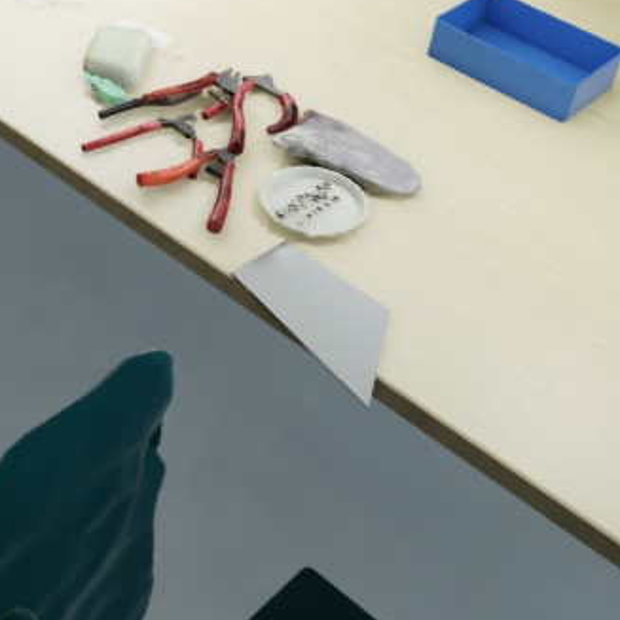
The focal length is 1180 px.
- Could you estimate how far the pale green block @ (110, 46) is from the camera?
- about 142 centimeters
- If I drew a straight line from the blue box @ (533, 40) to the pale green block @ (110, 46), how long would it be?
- about 59 centimeters
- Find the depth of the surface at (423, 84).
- about 152 centimeters
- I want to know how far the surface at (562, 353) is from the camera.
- about 119 centimeters
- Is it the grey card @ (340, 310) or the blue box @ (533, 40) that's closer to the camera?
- the grey card
